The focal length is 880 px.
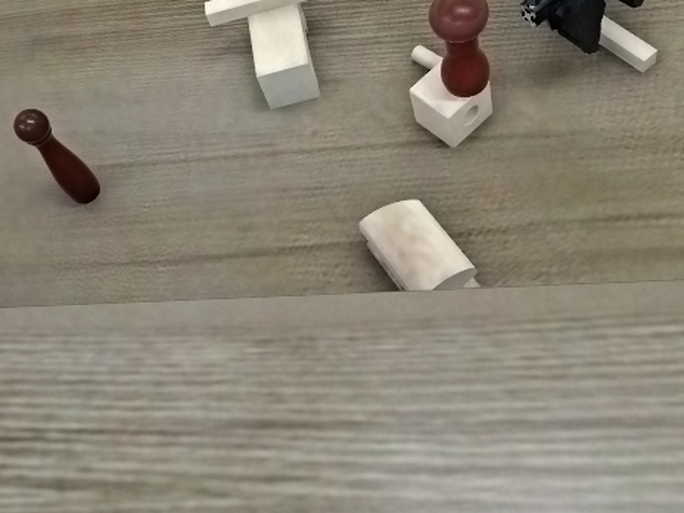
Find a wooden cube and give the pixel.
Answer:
(460, 112)

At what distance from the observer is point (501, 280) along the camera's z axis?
1.384ft

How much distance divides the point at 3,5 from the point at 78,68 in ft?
0.308

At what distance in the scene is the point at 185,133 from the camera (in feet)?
1.656

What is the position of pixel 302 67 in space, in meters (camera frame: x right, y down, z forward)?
(-0.022, -0.103, 0.474)

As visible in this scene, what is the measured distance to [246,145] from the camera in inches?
19.36

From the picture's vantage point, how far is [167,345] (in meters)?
0.288

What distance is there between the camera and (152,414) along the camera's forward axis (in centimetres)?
27.7

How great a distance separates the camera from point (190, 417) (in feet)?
0.899

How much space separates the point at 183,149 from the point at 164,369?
0.239m

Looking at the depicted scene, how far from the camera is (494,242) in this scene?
43.2 cm

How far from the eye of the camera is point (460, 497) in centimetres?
24.7

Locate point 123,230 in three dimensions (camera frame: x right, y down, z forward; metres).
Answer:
(-0.121, -0.014, 0.481)

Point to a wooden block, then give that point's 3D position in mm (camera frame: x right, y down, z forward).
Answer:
(404,238), at (29, -9, 408)
